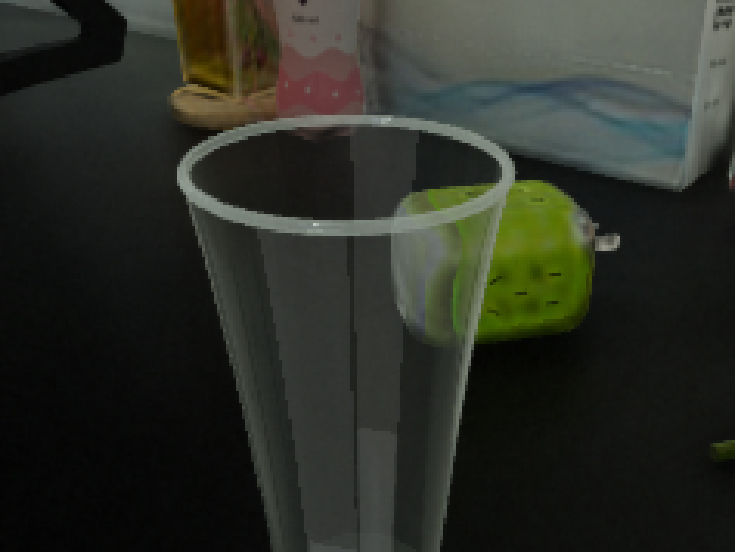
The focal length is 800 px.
### Distance from camera to the surface at x=7, y=66: does it exceed 0.39 metres? Format: JSON
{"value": false}

### Distance to the surface at x=324, y=88 exceeds distance to the surface at x=513, y=268 by how much in metres? A rough figure will do. Format: JSON
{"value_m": 0.25}

### Tell me how far into the scene the clear drinking glass near x=351, y=308 sits, measured from the camera. Measure in metres. A rough figure will do. Format: JSON
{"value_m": 0.10}

